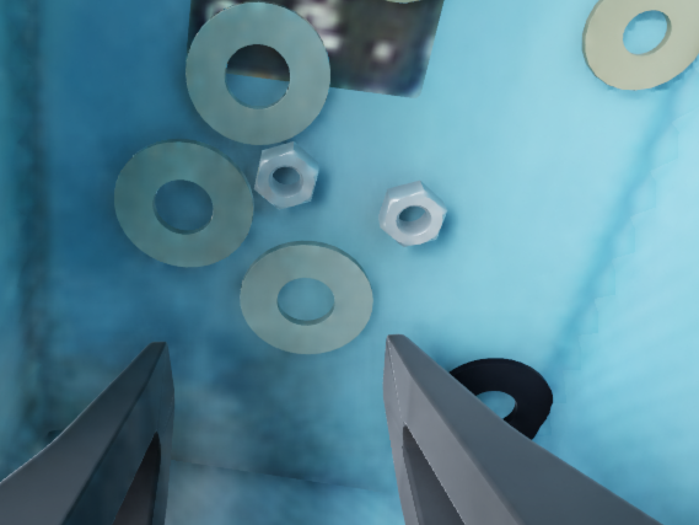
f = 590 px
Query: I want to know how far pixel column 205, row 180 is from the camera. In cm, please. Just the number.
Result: 10.0
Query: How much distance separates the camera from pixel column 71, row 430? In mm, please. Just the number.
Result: 70
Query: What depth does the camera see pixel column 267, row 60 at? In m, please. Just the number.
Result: 0.091
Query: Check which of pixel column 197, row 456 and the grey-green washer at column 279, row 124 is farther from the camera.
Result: pixel column 197, row 456
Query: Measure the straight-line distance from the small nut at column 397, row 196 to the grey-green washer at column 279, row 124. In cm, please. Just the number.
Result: 2.3
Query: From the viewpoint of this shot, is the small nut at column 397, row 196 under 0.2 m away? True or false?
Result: True.
